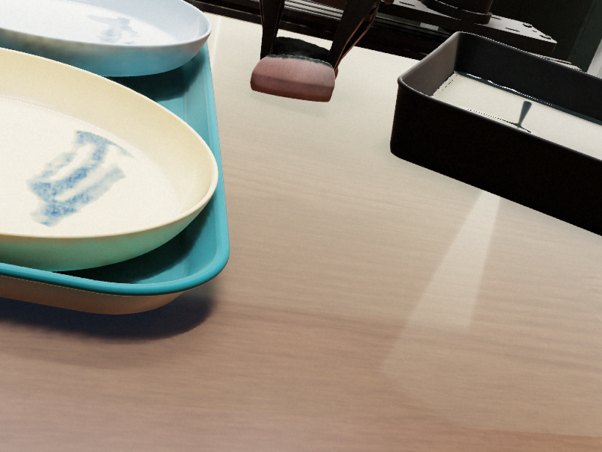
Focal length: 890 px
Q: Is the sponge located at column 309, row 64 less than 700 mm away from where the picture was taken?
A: Yep
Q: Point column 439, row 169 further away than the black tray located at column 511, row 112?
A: Nope
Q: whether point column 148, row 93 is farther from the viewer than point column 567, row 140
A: Nope
